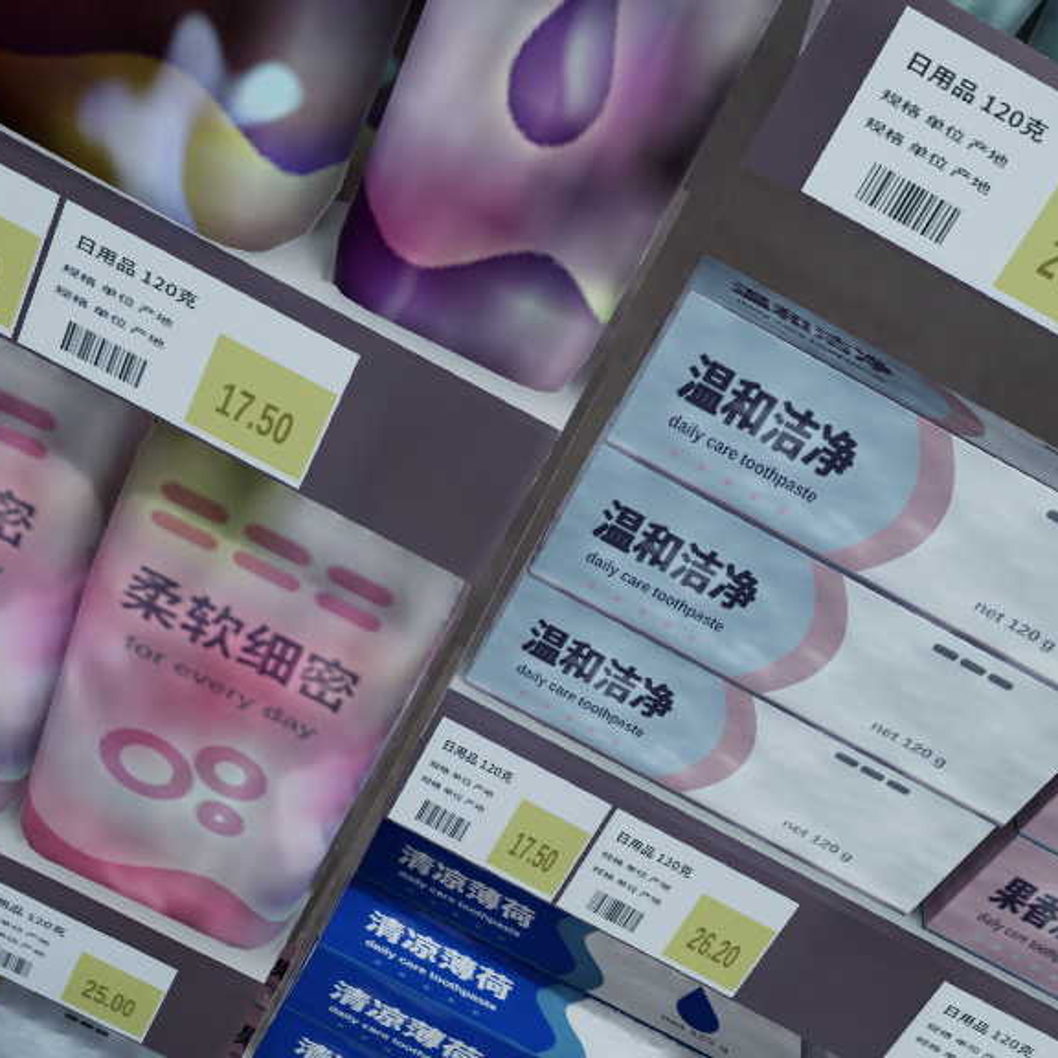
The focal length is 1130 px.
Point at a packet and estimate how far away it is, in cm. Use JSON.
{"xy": [439, 230], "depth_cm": 30.1}
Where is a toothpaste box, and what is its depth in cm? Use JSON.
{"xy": [660, 572], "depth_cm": 33.5}
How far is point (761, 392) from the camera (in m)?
0.304
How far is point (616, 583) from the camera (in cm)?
34.0
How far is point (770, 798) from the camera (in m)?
0.368
